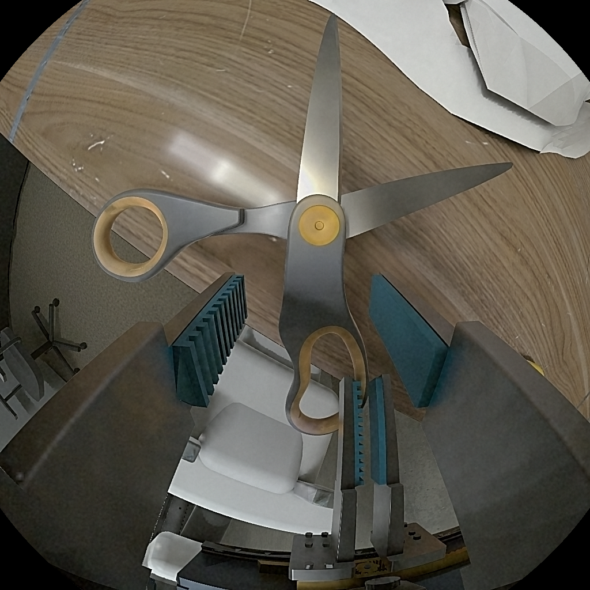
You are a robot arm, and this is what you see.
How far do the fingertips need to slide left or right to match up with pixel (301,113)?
Left: 0.3 centimeters
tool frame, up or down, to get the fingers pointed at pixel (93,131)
Up
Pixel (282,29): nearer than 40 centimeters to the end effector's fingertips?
Yes
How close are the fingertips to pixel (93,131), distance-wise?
About 22.4 centimeters
